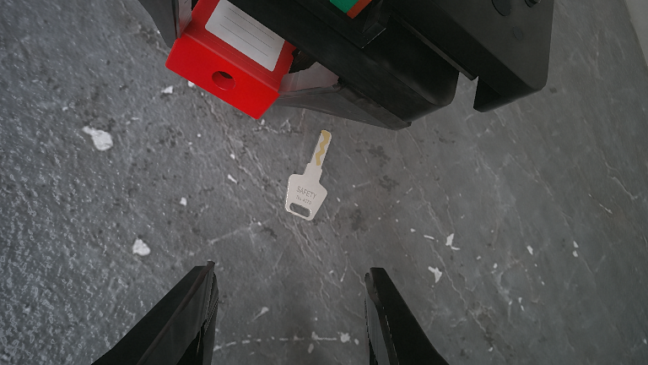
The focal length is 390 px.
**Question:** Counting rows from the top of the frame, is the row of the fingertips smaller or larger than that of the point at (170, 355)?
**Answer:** Smaller.

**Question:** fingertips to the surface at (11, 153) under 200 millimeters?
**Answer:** Yes.

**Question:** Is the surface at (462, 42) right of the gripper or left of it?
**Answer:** Right.

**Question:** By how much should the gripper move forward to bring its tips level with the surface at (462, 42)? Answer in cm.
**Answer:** 0.5 centimeters.

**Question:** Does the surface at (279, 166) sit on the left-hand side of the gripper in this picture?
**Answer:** Yes.

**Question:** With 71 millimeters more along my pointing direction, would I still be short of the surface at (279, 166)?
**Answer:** Yes.

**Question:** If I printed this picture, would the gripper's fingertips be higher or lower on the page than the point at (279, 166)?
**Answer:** Lower.

